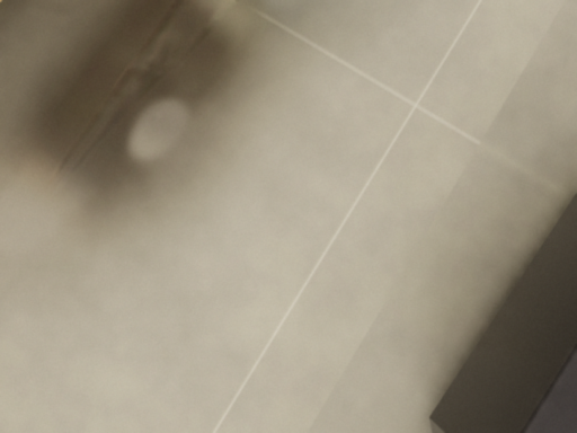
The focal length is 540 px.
The spot at <516, 153>: more than 50 centimeters from the lens or not? (yes/no)
=> Yes
The spot at <45, 37>: more than 49 centimeters from the lens or not? (yes/no)
=> Yes
The spot at <299, 138>: more than 30 centimeters from the lens or not? (yes/no)
=> Yes
The spot at <238, 244>: more than 44 centimeters from the lens or not? (yes/no)
=> Yes
The spot at <276, 289>: more than 40 centimeters from the lens or not? (yes/no)
=> Yes
The spot at <115, 286>: more than 100 centimeters from the lens or not? (yes/no)
=> No
